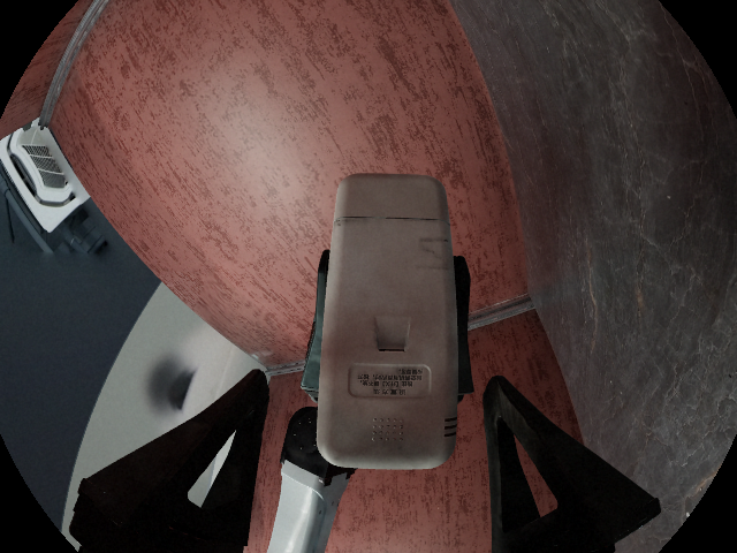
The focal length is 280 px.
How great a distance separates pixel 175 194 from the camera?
0.490 metres

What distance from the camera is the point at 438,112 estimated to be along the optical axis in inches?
15.81

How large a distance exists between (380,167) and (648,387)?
508mm

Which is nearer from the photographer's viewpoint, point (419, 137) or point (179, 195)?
point (419, 137)

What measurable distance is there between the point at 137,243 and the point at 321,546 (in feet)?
2.675

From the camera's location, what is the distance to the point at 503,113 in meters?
0.334

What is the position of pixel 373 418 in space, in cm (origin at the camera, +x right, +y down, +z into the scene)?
(0.2, 5.1, 9.1)

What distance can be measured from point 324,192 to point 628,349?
532mm

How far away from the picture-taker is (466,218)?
1.784ft

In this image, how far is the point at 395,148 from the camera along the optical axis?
447 millimetres

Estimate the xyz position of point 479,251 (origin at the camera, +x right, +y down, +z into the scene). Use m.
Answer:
(0.257, -0.057, 0.602)

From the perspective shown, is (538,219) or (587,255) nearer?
(587,255)

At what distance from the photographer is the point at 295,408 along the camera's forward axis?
83.0cm

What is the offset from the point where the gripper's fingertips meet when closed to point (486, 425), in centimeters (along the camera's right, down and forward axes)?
(4.4, 1.6, -0.6)

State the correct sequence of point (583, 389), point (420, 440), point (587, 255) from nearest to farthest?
1. point (420, 440)
2. point (587, 255)
3. point (583, 389)

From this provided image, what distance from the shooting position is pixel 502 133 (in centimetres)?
38.4

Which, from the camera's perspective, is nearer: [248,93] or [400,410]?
[400,410]

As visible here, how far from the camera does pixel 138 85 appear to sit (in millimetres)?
319

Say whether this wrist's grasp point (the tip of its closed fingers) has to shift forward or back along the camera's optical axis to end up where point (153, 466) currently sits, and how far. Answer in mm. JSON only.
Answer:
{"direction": "back", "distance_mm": 59}

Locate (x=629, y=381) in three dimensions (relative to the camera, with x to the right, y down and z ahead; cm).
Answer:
(28.7, 11.6, 19.0)

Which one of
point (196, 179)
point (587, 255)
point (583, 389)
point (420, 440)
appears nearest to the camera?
point (420, 440)

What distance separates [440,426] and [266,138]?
50.0cm

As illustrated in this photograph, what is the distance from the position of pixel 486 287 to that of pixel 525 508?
669 mm

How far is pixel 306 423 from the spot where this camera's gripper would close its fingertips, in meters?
0.172

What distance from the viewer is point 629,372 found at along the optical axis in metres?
0.190

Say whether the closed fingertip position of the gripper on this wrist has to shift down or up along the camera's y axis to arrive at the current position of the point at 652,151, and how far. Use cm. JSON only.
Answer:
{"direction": "up", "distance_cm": 12.4}

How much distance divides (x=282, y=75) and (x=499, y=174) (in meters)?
0.435
